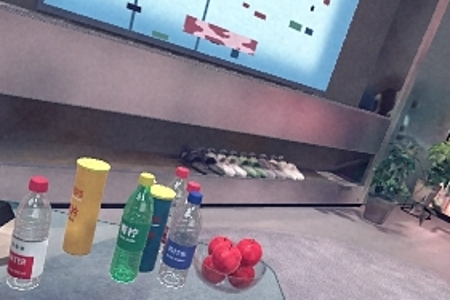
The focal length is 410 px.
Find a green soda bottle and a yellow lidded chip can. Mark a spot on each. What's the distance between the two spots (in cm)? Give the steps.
Green soda bottle: pixel (127, 268), depth ~ 88.7 cm
Yellow lidded chip can: pixel (79, 227), depth ~ 92.7 cm
Gap across the image ~ 14.7 cm
Depth gap = 92.7 - 88.7 = 4.0 cm
Total distance = sqrt(gap across the image**2 + depth gap**2) = sqrt(14.7**2 + 4.0**2) = 15.2 cm
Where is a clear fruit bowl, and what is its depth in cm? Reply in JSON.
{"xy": [221, 284], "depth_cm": 93.4}
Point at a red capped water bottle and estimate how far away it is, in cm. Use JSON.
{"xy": [34, 235], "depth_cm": 74.6}
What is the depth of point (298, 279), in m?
2.030
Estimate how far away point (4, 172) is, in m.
1.756
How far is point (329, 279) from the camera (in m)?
2.135
